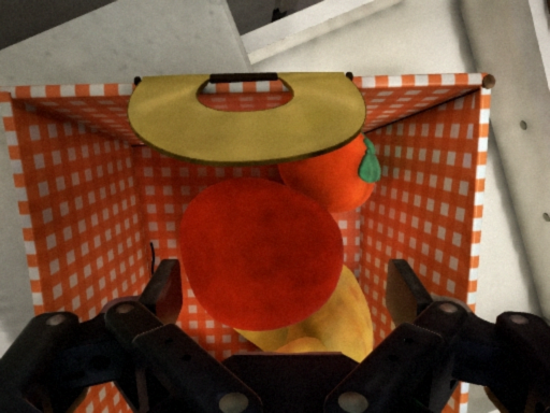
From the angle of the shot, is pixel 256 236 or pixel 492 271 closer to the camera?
pixel 256 236

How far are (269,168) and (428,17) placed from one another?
254 millimetres

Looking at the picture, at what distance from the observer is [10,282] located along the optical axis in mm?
266

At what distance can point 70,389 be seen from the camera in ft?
0.41

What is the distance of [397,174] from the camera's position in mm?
222

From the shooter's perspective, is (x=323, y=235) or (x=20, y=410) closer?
(x=20, y=410)

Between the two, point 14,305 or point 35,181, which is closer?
point 35,181

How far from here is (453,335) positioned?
0.12m

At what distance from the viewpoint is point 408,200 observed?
8.45 inches

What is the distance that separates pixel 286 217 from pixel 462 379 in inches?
3.55

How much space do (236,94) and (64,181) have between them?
3.32 inches

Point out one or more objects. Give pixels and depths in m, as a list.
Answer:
- red plush toy (285, 261): 0.177 m

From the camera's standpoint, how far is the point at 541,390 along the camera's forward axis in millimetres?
104

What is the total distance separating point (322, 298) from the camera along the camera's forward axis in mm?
196

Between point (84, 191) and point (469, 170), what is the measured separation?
0.545ft

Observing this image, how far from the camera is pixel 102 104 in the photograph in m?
0.16

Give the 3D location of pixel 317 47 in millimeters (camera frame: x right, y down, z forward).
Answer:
(39, -147, 398)

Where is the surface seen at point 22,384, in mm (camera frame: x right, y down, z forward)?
(-58, 41, 99)
